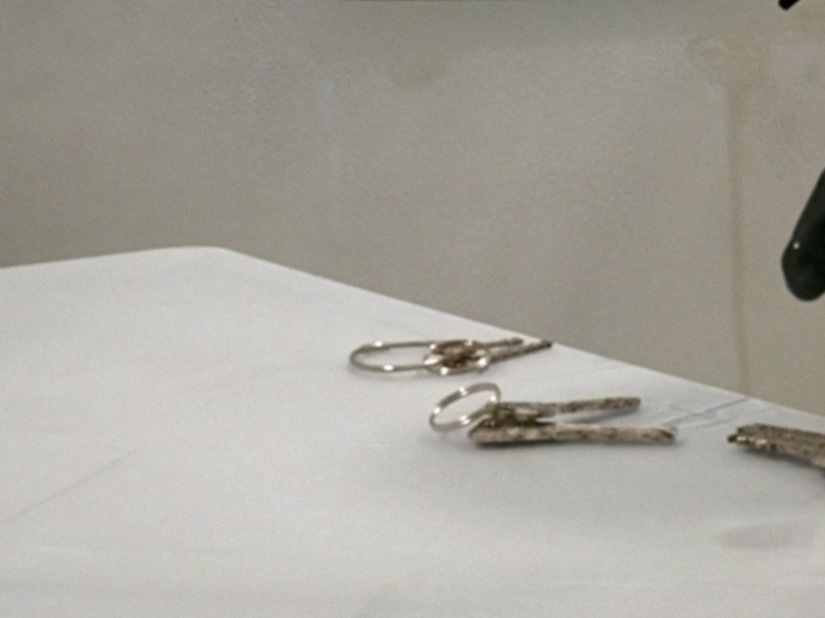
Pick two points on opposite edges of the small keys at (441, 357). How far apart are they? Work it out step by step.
Real size ≈ 5.9 cm
Endpoints: (348, 360), (515, 355)
Size in the image = √((515 − 348)² + (360 − 355)²) = 167 px
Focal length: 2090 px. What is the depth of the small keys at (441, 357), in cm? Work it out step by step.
Depth = focal length × real size ÷ size in the image = 2090 × 5.9 ÷ 167 = 73.8 cm
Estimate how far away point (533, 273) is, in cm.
129.2
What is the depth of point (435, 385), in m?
0.694
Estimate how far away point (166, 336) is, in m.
0.803
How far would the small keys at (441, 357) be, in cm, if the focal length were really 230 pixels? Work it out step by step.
Depth = focal length × real size ÷ size in the image = 230 × 5.9 ÷ 167 = 8.1 cm
